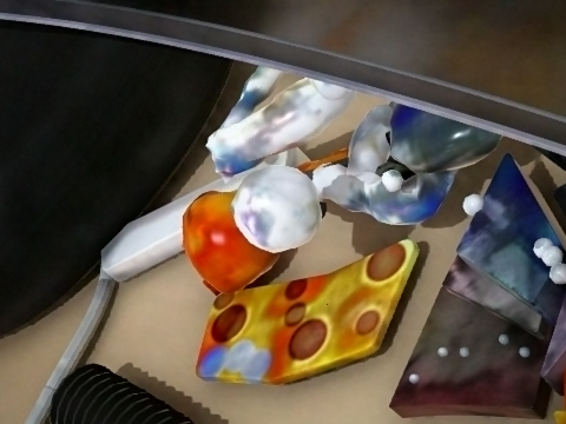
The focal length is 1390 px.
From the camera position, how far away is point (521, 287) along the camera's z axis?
1.208 feet

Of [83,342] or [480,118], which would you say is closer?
[480,118]

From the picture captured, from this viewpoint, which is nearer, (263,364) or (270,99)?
(263,364)

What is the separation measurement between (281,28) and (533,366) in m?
0.11

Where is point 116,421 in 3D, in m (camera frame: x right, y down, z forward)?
(-0.053, 0.066, 0.437)

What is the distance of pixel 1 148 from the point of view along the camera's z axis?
0.52m

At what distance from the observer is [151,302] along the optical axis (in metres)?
0.50

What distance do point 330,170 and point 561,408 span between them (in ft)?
0.38

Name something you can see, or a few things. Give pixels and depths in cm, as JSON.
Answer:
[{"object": "yellow charm", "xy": [324, 309], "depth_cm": 42.9}, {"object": "triangular trinket", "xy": [474, 317], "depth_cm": 39.0}]

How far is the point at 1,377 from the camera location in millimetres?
536

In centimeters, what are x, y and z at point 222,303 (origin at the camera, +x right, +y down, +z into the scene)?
(-2.0, 3.1, 46.3)

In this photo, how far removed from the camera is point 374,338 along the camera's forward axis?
40.8 centimetres

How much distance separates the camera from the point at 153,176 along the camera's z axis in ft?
1.71

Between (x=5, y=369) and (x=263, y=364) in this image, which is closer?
(x=263, y=364)

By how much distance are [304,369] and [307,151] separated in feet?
0.35

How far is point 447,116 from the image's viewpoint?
0.985ft

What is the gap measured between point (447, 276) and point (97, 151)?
0.529 ft

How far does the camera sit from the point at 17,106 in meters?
0.53
